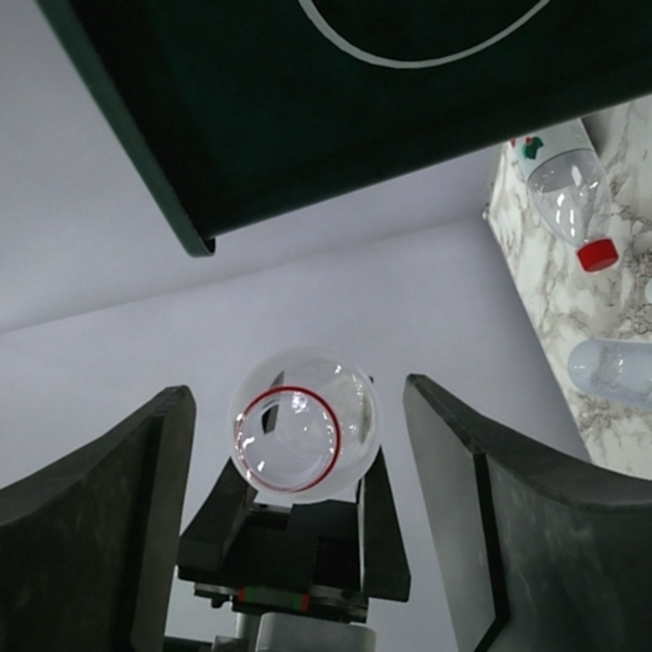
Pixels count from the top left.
Please estimate the fingertips' distance from pixel (229,230). (in centimeters)
=> The Euclidean distance from the gripper fingertips to pixel (229,230) is 19.1 cm.
Is pixel (474,139) within a radius of 10 cm around the gripper fingertips? Yes or no?
=> No.
What direction, left or right, puts the gripper in line with pixel (368,59)?
=> Relative to my fingers, pixel (368,59) is on my right.
What is the distance between the camera and pixel (368,59) (centimeters)?
=> The camera sees pixel (368,59) at a depth of 23.3 cm.
